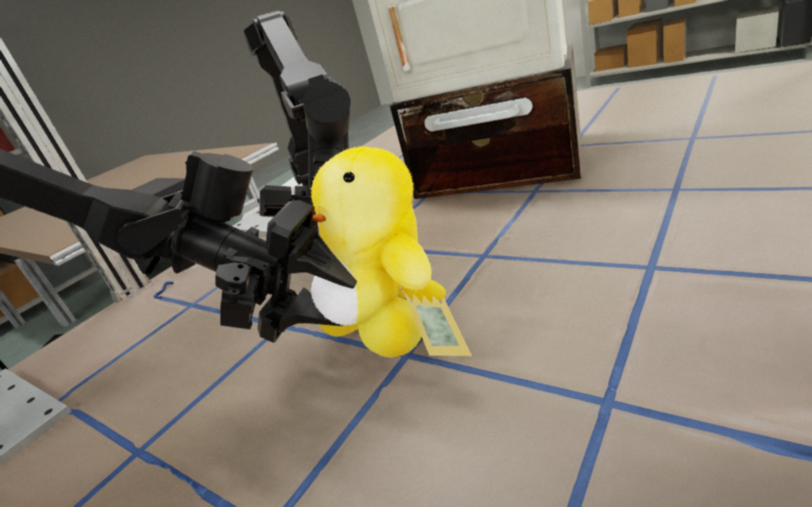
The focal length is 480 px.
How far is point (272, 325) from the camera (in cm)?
57.9
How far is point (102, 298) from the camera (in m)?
1.830
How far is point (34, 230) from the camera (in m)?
1.753
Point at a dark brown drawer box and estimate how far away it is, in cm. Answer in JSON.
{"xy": [446, 157], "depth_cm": 99.5}
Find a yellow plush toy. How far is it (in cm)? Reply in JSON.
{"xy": [380, 214], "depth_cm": 53.5}
